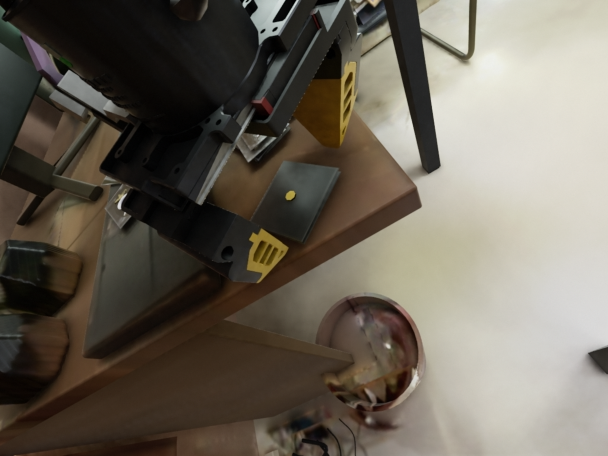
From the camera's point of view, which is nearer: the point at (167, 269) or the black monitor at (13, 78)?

the point at (167, 269)

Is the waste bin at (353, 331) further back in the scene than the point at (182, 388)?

yes

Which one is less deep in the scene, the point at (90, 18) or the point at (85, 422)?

the point at (90, 18)

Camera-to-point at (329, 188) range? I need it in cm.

approx. 19.4cm

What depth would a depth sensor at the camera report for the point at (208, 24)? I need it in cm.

approx. 8.1cm

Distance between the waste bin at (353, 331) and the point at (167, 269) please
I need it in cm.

approx. 48.4cm

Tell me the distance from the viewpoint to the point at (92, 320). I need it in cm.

approx. 22.9cm

